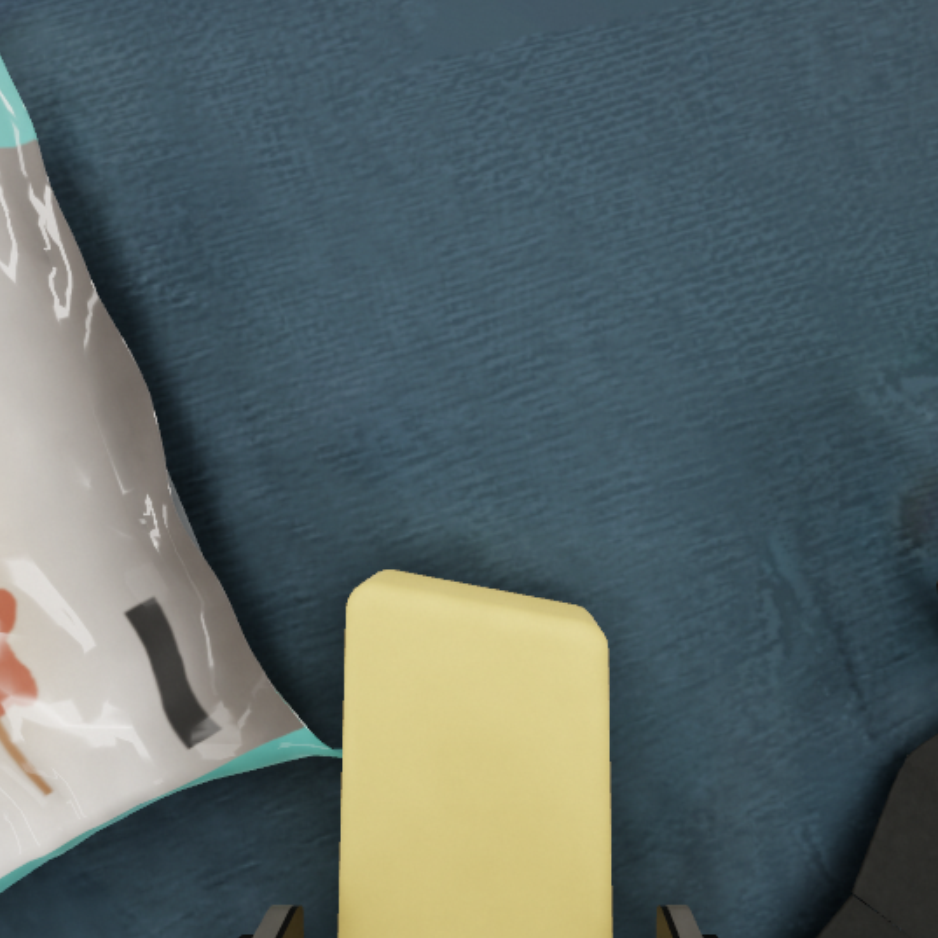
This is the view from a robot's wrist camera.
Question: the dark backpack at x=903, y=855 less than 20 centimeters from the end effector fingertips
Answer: Yes.

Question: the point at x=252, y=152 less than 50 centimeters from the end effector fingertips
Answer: Yes.

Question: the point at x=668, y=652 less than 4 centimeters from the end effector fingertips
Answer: No.

